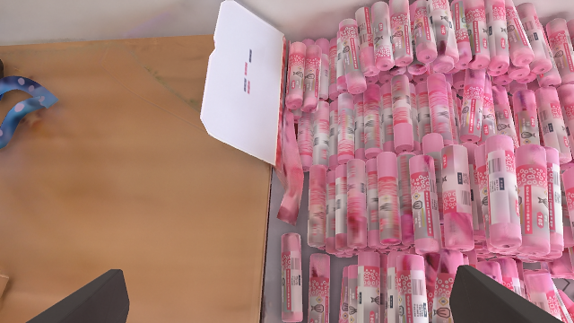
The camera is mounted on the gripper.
To get the tool pointing straight at pixel (407,321), which way do I go and by how much? 12.3 cm right, 26.6 cm down
If I wanted my jaws lined up with pixel (403,274), how far would I slide sideways? 12.4 cm right
Say whether pixel (394,213) is less than 70 cm from the pincer tips. (yes/no) yes
